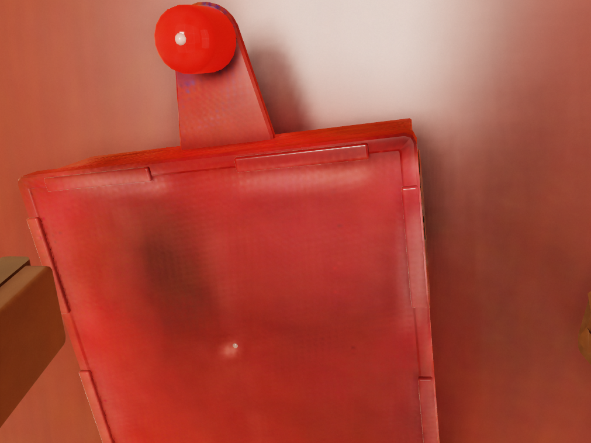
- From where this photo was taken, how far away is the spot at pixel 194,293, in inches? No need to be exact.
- 4 in
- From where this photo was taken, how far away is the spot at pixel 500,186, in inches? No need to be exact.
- 5 in
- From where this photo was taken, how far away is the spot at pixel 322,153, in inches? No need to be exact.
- 3 in
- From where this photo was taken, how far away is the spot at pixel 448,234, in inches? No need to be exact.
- 5 in
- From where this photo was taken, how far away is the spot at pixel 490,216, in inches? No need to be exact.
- 5 in
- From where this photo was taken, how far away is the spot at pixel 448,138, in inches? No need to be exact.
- 4 in
